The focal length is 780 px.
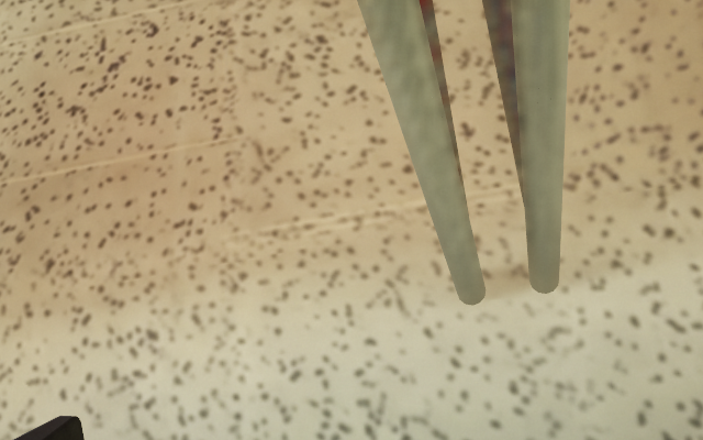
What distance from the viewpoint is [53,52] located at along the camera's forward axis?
1011 mm

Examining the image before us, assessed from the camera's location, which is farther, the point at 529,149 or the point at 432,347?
the point at 432,347

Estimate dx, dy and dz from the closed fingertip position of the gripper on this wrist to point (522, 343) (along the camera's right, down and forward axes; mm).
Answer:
(153, 81, 620)

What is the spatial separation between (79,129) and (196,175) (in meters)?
0.177

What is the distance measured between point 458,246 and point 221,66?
45.2cm

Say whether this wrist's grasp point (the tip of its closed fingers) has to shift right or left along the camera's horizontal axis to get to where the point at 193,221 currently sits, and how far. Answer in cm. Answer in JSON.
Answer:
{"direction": "left", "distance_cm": 18.0}

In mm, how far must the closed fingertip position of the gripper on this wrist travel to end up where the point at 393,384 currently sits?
645

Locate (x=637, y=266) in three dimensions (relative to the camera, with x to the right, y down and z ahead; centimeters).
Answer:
(26.8, 4.4, 73.6)

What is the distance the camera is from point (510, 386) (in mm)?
719

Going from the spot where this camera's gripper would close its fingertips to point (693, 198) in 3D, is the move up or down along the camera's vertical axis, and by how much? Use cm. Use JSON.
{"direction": "up", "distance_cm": 5.5}

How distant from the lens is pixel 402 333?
76.2cm

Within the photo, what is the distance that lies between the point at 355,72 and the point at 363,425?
393 mm

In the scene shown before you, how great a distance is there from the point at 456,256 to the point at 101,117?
52.3cm

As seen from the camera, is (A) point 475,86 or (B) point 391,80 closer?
(B) point 391,80

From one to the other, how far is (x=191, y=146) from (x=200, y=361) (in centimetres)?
25.3

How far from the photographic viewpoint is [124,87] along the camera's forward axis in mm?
962

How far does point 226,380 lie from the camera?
2.572ft

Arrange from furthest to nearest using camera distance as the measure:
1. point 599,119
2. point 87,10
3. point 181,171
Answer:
point 87,10
point 181,171
point 599,119

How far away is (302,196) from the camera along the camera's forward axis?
2.776 feet

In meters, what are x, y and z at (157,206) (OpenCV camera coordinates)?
(-0.218, -0.015, 0.883)

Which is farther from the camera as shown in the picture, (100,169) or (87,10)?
(87,10)

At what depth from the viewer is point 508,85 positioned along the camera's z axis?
2.067ft

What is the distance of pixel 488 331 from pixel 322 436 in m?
0.185

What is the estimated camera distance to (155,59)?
3.174ft

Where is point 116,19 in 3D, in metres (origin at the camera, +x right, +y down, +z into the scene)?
(-0.302, -0.258, 1.009)

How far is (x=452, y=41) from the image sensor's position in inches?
34.65

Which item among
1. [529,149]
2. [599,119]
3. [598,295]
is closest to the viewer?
[529,149]
